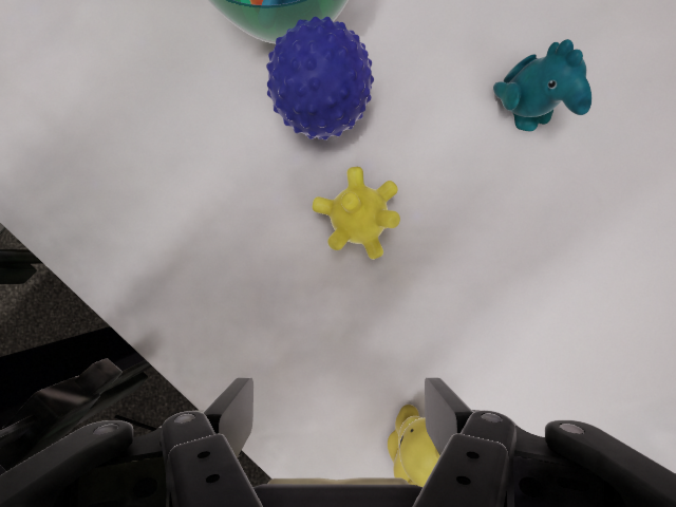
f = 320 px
how far in front of the tool tip is the purple ball at [310, 88], along the approach
Answer in a sentence.
Answer: Ignoring sideways offset, the purple ball at [310, 88] is ahead of the fingertips along the gripper's axis by 7.7 centimetres.
how far in front of the tool tip is the dark teal toy at [563, 70], along the approach
Answer in a sentence.
Answer: Ignoring sideways offset, the dark teal toy at [563, 70] is ahead of the fingertips along the gripper's axis by 8.7 centimetres.
how far in front of the tool tip is the yellow microbe toy at [350, 208], along the approach
Answer in a sentence.
Answer: Ignoring sideways offset, the yellow microbe toy at [350, 208] is ahead of the fingertips along the gripper's axis by 8.8 centimetres.
how far in front of the tool tip is the point at [650, 405], along the approach
Answer in a sentence.
Answer: Ignoring sideways offset, the point at [650, 405] is ahead of the fingertips along the gripper's axis by 15.2 centimetres.
how far in front of the tool tip is the point at [256, 71], along the approach
Answer in a sentence.
Answer: Ignoring sideways offset, the point at [256, 71] is ahead of the fingertips along the gripper's axis by 15.4 centimetres.
how far in front of the tool tip is the point at [61, 176], along the approach
Answer in a sentence.
Answer: Ignoring sideways offset, the point at [61, 176] is ahead of the fingertips along the gripper's axis by 15.9 centimetres.
Before grasping the dark teal toy at [563, 70], should you move the gripper right?
Answer: Yes
